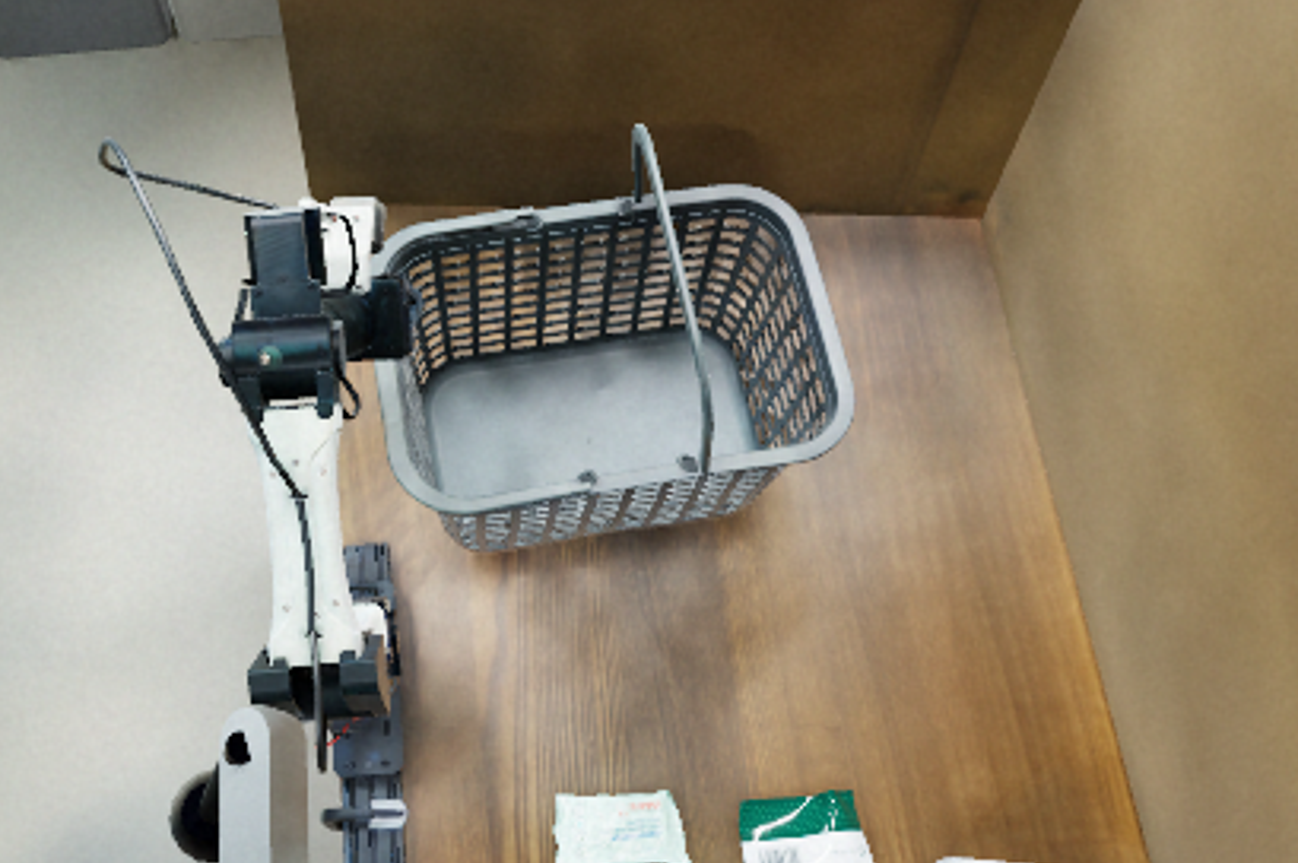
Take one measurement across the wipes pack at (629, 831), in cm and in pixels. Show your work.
Physical size ~ 12.6 cm
Opposite edges: (556, 836), (681, 828)
Size in the image = sqrt((681 - 556)**2 + (836 - 828)**2) = 125 px
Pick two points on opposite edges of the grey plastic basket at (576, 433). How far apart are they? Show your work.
Physical size ~ 44.0 cm
Opposite edges: (380, 410), (821, 278)
Size in the image = sqrt((821 - 380)**2 + (410 - 278)**2) = 460 px
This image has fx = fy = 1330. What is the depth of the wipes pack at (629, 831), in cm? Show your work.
Distance from the camera = focal length * physical size / size in the image = 1330 * 12.6 / 125 = 134.1 cm
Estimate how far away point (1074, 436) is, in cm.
140.8
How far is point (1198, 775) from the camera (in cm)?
121.6
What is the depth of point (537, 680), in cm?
139.8
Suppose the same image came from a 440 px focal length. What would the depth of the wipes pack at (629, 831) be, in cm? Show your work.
Distance from the camera = focal length * physical size / size in the image = 440 * 12.6 / 125 = 44.4 cm
